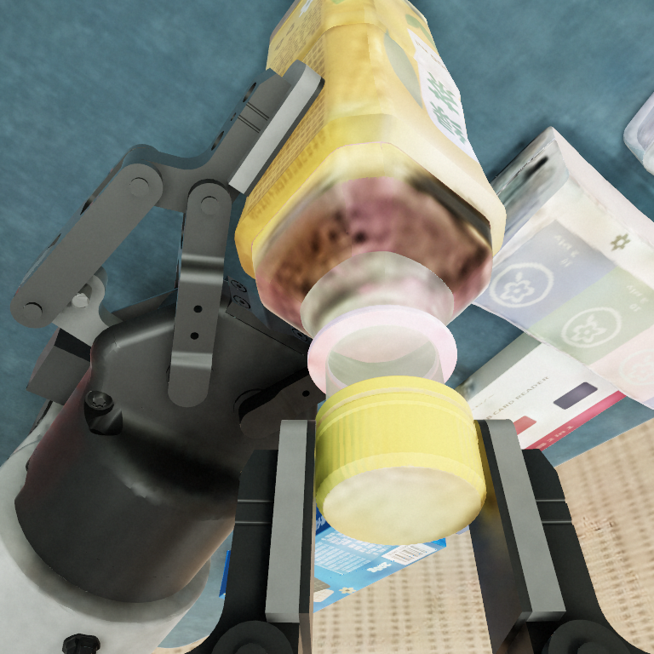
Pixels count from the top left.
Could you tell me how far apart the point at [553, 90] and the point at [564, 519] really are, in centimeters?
23.2cm
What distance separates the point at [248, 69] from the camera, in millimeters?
The point at [248, 69] sits about 271mm away.
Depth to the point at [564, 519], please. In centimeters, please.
Around 10.5cm.
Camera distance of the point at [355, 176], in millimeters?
Looks like 132mm.
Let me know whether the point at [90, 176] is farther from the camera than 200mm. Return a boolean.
True
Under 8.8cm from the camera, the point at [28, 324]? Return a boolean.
False
